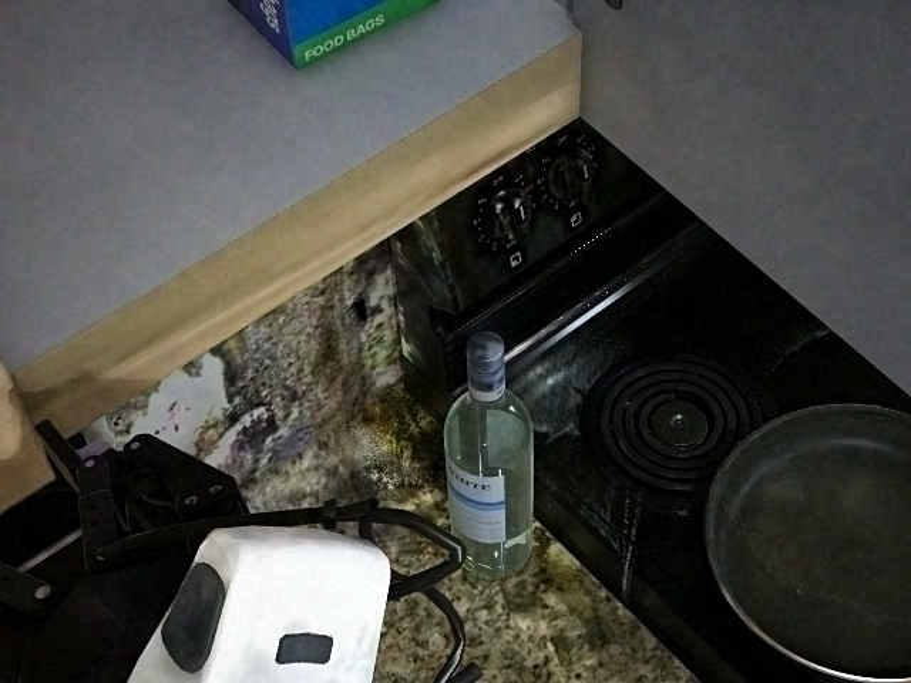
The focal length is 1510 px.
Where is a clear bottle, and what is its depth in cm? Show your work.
Pixel: (476, 480)
Edges: (446, 470), (533, 470)
Size in the image = 533 - 446 = 87 px
Physical size ≈ 7.4 cm
Distance from the camera = focal length * physical size / size in the image = 1510 * 7.4 / 87 = 128.4 cm
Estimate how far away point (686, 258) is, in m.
1.556
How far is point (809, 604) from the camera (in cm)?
129.7
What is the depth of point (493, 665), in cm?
134.3
